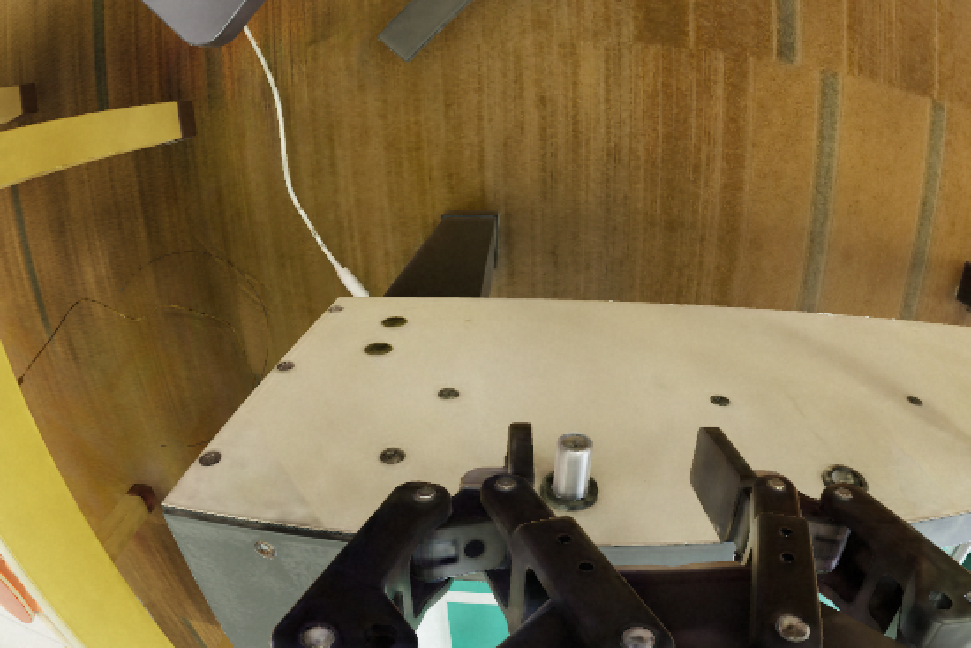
gripper advance to level with the foosball rod at (x=572, y=449): 4.2 cm.
point (x=479, y=444) separation from fingertips: 11.0 cm.
TCP centering move for the foosball rod at (x=572, y=449): Left by 0.9 cm, then down by 2.3 cm.
tool tip to point (x=620, y=419): 12.3 cm.
point (x=440, y=338) sideways correction: Left by 9.1 cm.
